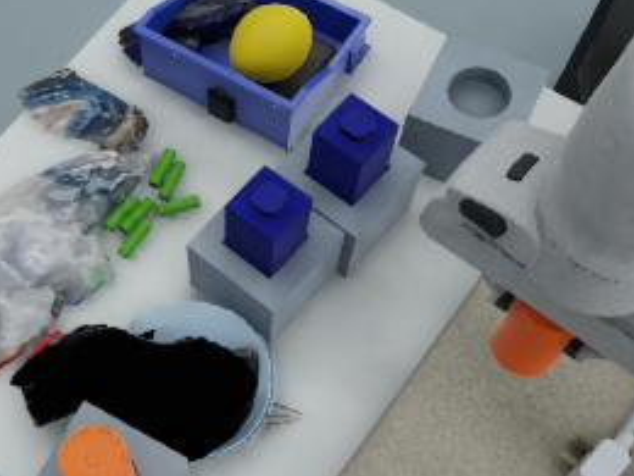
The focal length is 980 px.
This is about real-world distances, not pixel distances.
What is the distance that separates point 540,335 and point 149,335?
0.297 metres

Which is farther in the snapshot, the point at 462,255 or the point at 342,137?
the point at 342,137

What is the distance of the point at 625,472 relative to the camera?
79.2 cm

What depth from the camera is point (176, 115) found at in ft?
3.135

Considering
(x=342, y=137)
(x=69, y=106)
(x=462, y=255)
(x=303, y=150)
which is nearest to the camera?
(x=462, y=255)

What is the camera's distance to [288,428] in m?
0.829

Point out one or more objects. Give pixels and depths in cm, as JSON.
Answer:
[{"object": "blue bin", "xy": [176, 59], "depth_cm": 91.7}, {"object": "orange cylinder", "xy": [103, 474], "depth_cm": 65.2}]

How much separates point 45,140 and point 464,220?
1.492ft

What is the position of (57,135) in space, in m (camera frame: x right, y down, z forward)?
(-0.252, -0.101, 0.935)

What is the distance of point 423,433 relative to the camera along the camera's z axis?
2.591 feet

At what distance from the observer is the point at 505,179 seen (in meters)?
0.607

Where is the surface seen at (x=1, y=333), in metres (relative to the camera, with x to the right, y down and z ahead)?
(-0.275, 0.083, 0.826)

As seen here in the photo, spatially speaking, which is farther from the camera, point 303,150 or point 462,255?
point 303,150

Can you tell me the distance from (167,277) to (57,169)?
152 mm

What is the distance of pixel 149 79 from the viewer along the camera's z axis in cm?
97.2

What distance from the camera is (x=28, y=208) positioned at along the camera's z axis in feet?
2.891

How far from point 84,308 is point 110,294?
0.028 metres

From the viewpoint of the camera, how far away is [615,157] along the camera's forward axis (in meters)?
0.491
